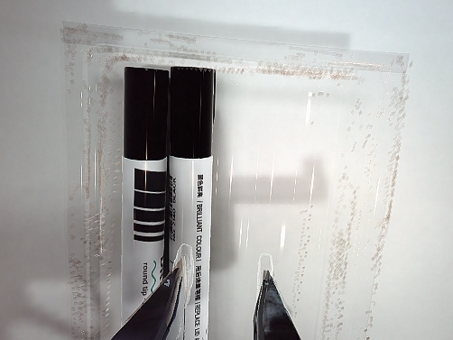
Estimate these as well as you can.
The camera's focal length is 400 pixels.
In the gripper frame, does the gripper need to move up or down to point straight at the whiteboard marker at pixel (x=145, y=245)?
For pointing at the whiteboard marker at pixel (x=145, y=245), the required vertical shift in gripper coordinates is down.
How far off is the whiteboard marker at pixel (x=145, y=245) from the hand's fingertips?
Distance from the claw tips to the whiteboard marker at pixel (x=145, y=245) is estimated at 43 millimetres.
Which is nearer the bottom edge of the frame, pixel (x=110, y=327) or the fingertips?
Pixel (x=110, y=327) is nearer the bottom of the frame than the fingertips.
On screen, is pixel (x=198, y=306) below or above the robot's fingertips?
Pixel (x=198, y=306) appears below the robot's fingertips in the photo.
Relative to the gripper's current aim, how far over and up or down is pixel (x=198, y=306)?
The gripper is lined up with pixel (x=198, y=306) once it moves 15 millimetres left and 39 millimetres down.
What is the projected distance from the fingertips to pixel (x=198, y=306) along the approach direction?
The forward offset of pixel (x=198, y=306) from the gripper's fingertips along the tool axis is 19 millimetres.
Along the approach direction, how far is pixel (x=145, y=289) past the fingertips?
The forward distance from the fingertips along the gripper's axis to pixel (x=145, y=289) is 19 millimetres.
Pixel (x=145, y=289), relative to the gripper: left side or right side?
From the hand's current position, pixel (x=145, y=289) is to the left.
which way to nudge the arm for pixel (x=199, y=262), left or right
For alignment with pixel (x=199, y=262), the direction of travel is left.
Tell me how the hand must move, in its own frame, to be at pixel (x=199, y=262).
In the end effector's own frame, reaching pixel (x=199, y=262) takes a move of 14 millimetres left, 22 millimetres down and 24 millimetres forward.
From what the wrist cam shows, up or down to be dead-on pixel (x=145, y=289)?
In the wrist camera frame, the gripper points at pixel (x=145, y=289) by going down.
